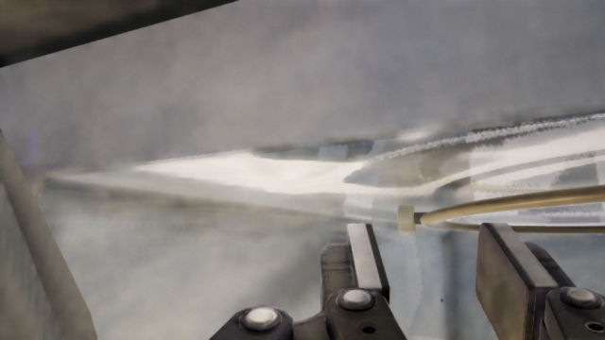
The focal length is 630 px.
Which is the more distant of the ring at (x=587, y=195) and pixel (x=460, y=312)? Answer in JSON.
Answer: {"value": "pixel (x=460, y=312)"}
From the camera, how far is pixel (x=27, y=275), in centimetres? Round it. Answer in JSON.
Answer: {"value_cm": 2}
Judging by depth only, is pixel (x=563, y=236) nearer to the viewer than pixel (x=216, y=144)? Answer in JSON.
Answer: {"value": false}
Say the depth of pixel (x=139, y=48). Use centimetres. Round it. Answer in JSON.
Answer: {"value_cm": 12}
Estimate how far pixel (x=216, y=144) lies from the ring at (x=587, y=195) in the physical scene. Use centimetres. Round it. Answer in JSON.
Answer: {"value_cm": 7}
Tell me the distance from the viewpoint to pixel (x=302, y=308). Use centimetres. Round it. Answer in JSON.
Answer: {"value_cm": 22}
